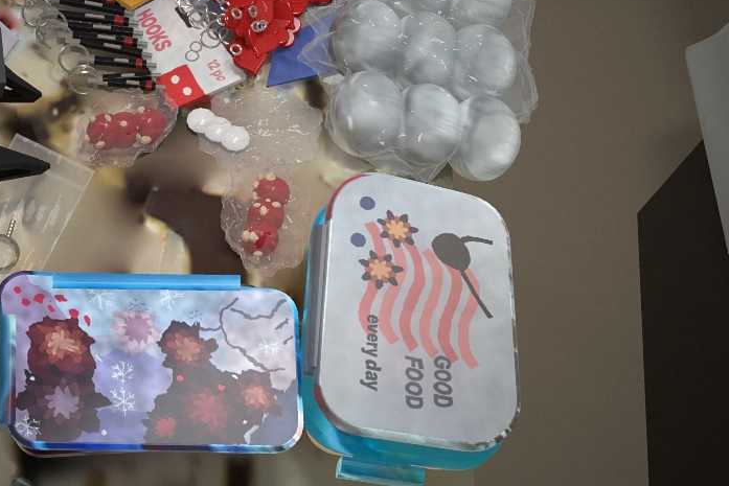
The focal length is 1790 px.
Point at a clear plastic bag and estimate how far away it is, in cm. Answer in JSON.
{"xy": [114, 124], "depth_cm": 137.2}
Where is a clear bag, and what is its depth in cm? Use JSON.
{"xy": [260, 113], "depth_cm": 141.6}
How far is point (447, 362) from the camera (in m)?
1.252
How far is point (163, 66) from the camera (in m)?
1.433
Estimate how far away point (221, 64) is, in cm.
144.1
